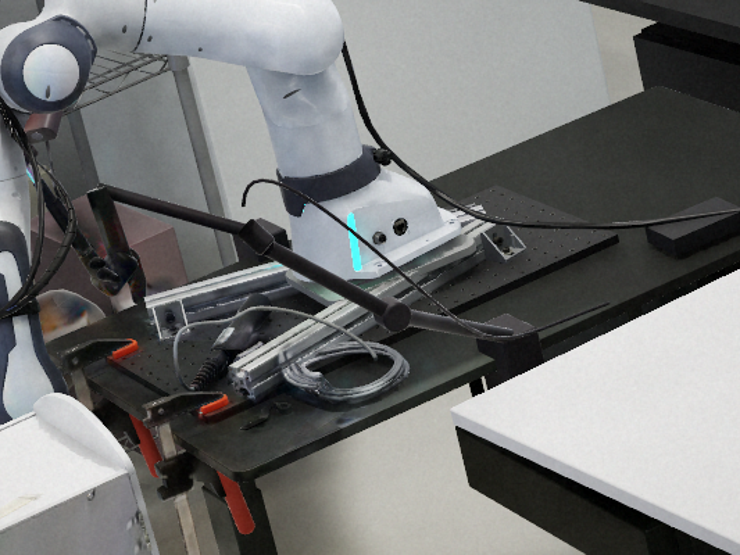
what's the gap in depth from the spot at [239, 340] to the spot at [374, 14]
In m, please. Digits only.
1.54
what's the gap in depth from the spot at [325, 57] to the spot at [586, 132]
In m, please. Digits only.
0.64
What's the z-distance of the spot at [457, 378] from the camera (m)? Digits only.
4.10
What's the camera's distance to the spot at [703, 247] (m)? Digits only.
4.29
